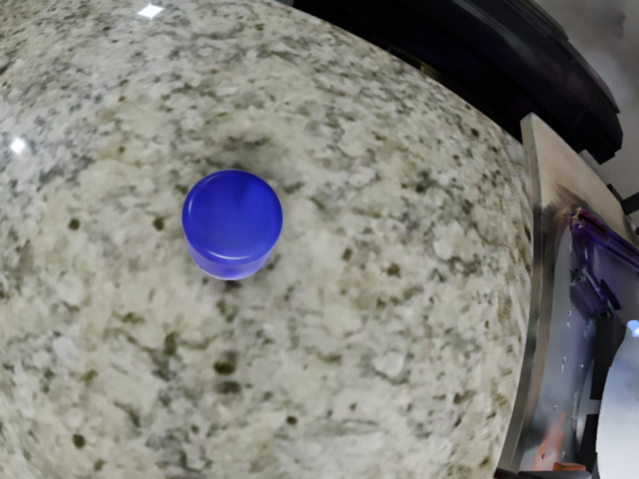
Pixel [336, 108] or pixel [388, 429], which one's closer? Looking at pixel [388, 429] and pixel [336, 108], the camera sits closer to pixel [388, 429].
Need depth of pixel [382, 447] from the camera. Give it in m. Looking through the camera, pixel [382, 447] is about 0.098 m away.
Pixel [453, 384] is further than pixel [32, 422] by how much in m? Subtracting the depth of pixel [32, 422] from that of pixel [453, 384] gives 0.052 m.
